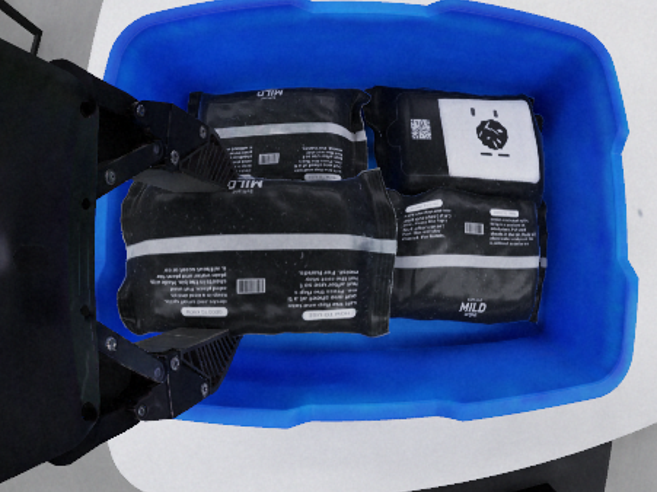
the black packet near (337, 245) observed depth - 16.8 cm
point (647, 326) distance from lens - 24.4 cm
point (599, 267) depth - 19.4 cm
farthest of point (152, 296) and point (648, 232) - point (648, 232)
